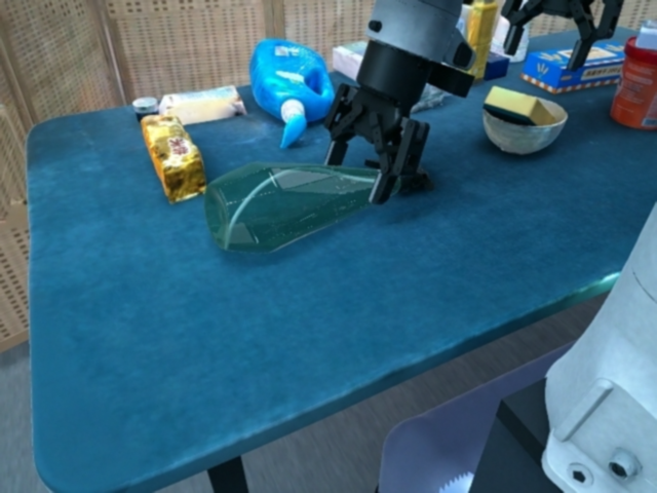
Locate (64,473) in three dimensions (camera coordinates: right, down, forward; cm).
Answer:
(-19.2, 16.5, 35.6)

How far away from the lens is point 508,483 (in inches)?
17.04

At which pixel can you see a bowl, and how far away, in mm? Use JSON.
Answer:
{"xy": [512, 138], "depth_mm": 695}

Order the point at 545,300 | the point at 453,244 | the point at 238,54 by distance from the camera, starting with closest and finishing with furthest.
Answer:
the point at 545,300, the point at 453,244, the point at 238,54

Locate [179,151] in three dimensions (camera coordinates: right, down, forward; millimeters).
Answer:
(-195, -124, 644)

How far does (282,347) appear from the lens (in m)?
0.45

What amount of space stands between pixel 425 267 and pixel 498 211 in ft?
0.50

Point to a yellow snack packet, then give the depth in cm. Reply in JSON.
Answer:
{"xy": [178, 173], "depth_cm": 62.5}

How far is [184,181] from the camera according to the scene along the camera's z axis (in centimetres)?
63.5

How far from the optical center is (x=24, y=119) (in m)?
1.06

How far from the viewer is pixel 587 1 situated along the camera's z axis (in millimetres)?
611

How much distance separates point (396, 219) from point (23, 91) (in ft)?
2.97

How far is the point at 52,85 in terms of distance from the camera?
116.3 centimetres

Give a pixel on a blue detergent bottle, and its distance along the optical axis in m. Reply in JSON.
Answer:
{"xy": [300, 68], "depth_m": 0.833}

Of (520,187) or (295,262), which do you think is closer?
(295,262)

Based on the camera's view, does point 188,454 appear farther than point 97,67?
No

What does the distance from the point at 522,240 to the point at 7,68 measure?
3.403ft

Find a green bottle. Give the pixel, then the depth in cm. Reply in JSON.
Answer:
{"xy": [285, 203], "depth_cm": 49.9}

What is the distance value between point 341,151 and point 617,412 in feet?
1.36

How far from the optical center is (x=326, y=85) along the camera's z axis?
86.4 centimetres

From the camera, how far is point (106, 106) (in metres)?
1.44
